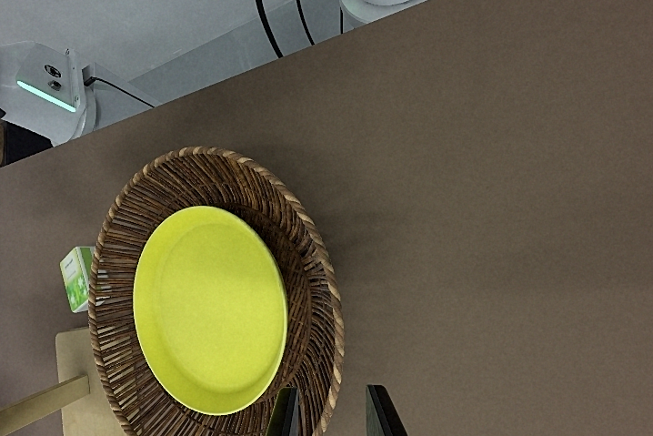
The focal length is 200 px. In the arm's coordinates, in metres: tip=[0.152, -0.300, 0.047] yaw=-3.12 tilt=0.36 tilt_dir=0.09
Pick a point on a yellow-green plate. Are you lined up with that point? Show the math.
Yellow-green plate: pixel (215, 295)
Spot straight below the gripper: (368, 317)
Offset right in the image ~ -0.146 m
Offset up in the image ~ 0.008 m
Image right, in the arm's axes = (cos(yaw), sin(yaw)) = (cos(-3.12), sin(-3.12)) = (-1.000, -0.022)
Image up, in the arm's axes = (-sin(yaw), cos(yaw)) = (0.022, -1.000)
Move = offset right * image right + offset up * image up = -0.146 * (-1.000, -0.022) + 0.008 * (0.022, -1.000) = (0.146, -0.005) m
Target = tip + move = (0.152, -0.300) + (0.146, -0.005) = (0.298, -0.305) m
Distance to move = sqrt(0.146**2 + (-0.005)**2) = 0.146 m
Lined up (within 0.02 m)? 0.146 >= 0.02, so no
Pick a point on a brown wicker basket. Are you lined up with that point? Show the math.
Brown wicker basket: pixel (288, 266)
Spot straight below the gripper: (368, 317)
Offset right in the image ~ -0.068 m
Offset up in the image ~ 0.038 m
Image right, in the arm's axes = (cos(yaw), sin(yaw)) = (cos(-3.12), sin(-3.12)) = (-1.000, -0.022)
Image up, in the arm's axes = (-sin(yaw), cos(yaw)) = (0.022, -1.000)
Move = offset right * image right + offset up * image up = -0.068 * (-1.000, -0.022) + 0.038 * (0.022, -1.000) = (0.069, -0.037) m
Target = tip + move = (0.152, -0.300) + (0.069, -0.037) = (0.221, -0.337) m
Distance to move = sqrt(0.069**2 + (-0.037)**2) = 0.078 m
Lined up (within 0.02 m)? 0.078 >= 0.02, so no
